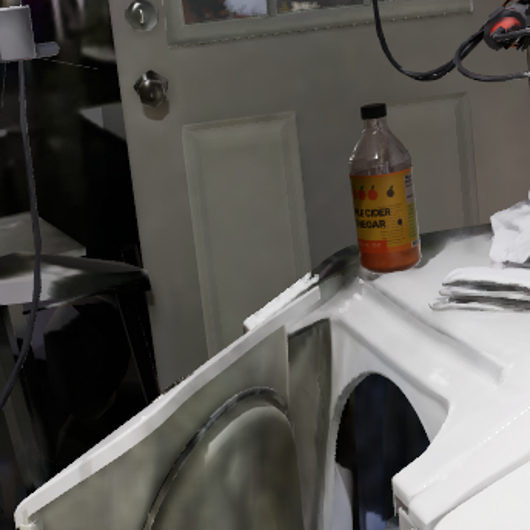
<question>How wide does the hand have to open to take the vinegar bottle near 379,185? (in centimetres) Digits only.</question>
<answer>7</answer>
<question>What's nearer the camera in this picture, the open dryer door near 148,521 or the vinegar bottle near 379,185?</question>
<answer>open dryer door</answer>
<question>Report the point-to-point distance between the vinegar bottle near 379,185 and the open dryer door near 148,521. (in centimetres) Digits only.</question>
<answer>50</answer>
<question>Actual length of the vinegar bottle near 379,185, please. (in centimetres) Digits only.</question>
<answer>17</answer>
